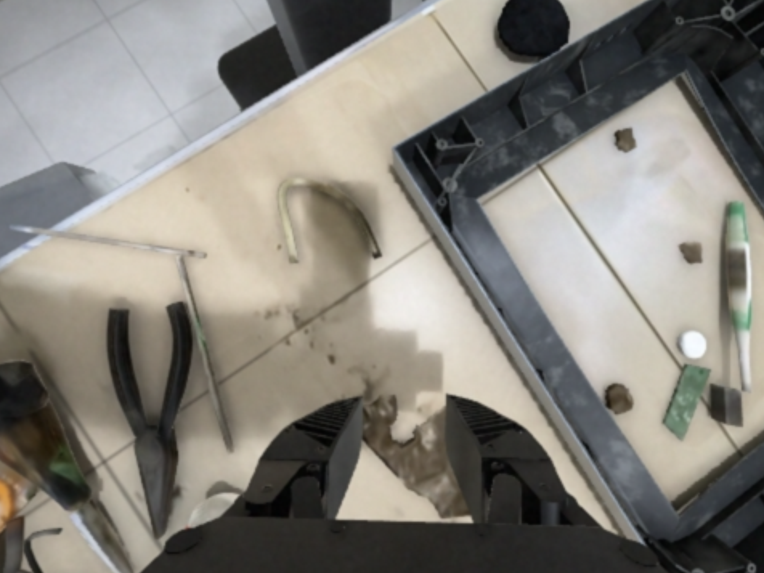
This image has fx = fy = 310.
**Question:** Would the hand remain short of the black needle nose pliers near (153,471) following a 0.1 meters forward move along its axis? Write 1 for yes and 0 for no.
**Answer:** 0

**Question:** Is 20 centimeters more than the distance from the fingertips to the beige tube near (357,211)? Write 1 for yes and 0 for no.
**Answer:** 1

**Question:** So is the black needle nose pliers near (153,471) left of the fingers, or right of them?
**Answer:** left

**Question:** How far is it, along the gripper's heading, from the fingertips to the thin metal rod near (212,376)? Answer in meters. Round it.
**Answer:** 0.07

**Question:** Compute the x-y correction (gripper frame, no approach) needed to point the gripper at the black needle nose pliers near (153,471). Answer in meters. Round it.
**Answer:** left: 0.17, down: 0.06

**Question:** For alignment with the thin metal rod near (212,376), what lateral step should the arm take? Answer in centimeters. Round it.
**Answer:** left: 14

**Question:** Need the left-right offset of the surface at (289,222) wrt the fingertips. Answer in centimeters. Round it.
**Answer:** left: 9

